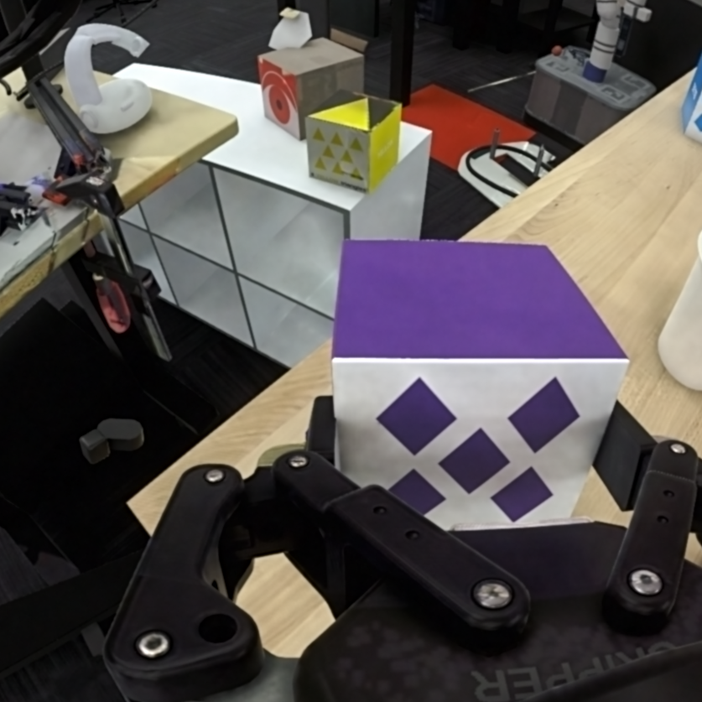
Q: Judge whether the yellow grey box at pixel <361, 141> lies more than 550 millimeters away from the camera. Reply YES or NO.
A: YES
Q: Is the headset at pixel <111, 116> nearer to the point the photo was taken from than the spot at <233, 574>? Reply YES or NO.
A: NO
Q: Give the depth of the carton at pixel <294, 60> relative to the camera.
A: Roughly 837 millimeters from the viewpoint.
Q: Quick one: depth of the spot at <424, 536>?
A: The depth is 80 millimeters.
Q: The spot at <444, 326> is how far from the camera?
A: Around 141 millimeters.
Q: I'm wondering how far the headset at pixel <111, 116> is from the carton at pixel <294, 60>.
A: The distance is about 487 millimeters.
